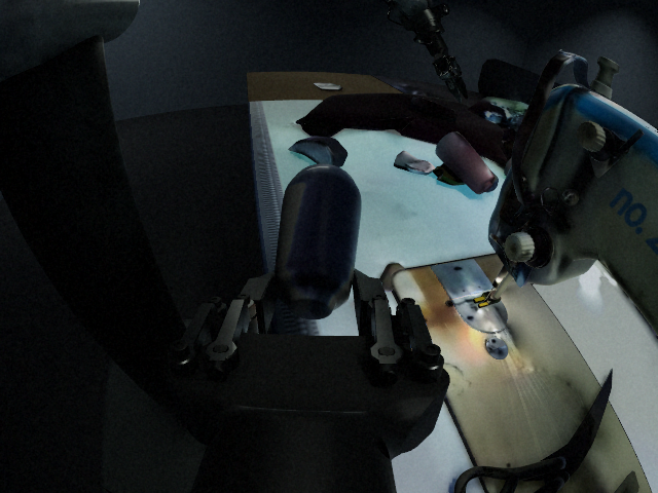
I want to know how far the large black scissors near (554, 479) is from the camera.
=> I'd estimate 14.2 cm.
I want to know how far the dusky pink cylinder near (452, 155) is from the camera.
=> I'd estimate 45.9 cm.
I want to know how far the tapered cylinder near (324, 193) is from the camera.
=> I'd estimate 19.6 cm.
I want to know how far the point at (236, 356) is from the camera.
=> I'd estimate 8.8 cm.
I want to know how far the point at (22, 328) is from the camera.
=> I'd estimate 86.1 cm.
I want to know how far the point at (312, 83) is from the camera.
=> I'd estimate 99.3 cm.
